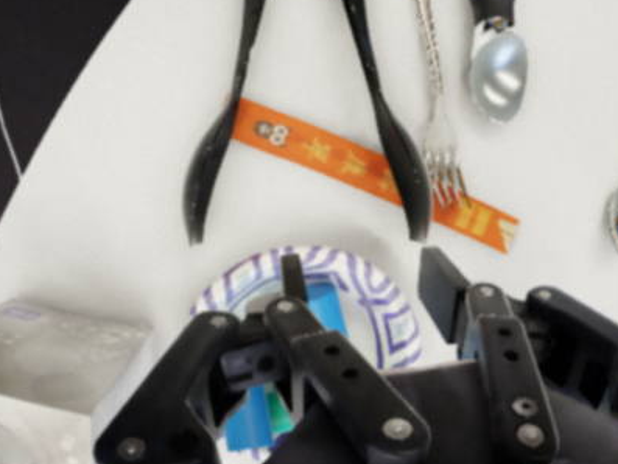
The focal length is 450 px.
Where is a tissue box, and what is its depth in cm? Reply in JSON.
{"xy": [28, 365], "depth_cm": 19.8}
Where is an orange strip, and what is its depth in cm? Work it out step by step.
Position in the image: (282, 126)
Edge pixels: (236, 117), (393, 180)
Span in pixels = sqrt((393 - 236)^2 + (180 - 117)^2) = 169 px
Actual span ≈ 10.9 cm
Depth = focal length * actual span / span in pixels = 450 * 10.9 / 169 = 29.0 cm
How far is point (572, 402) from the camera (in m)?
0.080
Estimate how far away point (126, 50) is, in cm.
27.1
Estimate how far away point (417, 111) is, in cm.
28.7
